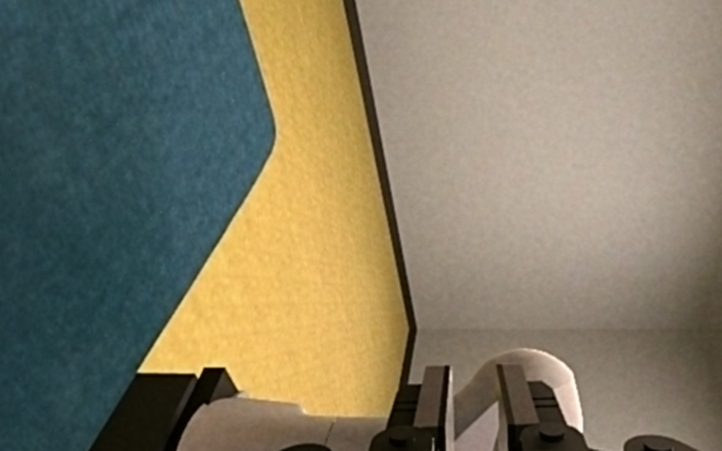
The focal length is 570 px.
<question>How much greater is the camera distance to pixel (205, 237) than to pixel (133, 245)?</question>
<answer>11.6 centimetres behind.</answer>
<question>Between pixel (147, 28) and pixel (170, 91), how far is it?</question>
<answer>Around 6.1 centimetres, point to point.</answer>
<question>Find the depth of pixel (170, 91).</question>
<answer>I'd estimate 62.2 centimetres.</answer>
